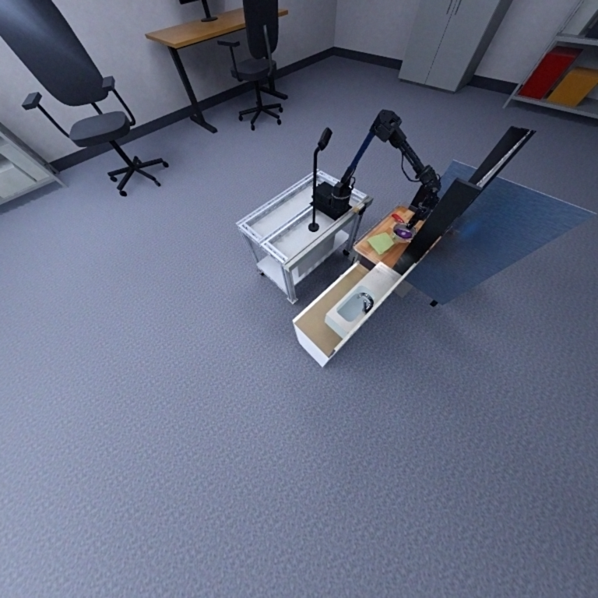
The green cloth seen at (382, 244) appears at a camera distance of 822 mm.
Measured from the camera, point (579, 281) is 1240 mm away.
Along the optical axis, point (134, 274) lies beyond point (353, 539) by 696 mm.
The estimated depth of point (145, 508) from the camera is 868 mm.
In this image, the depth of point (199, 371) is roughly 1124 mm.
Relative to the camera, point (156, 470) sits at a depth of 927 mm.
In camera coordinates, point (204, 314) has a depth of 1293 mm.
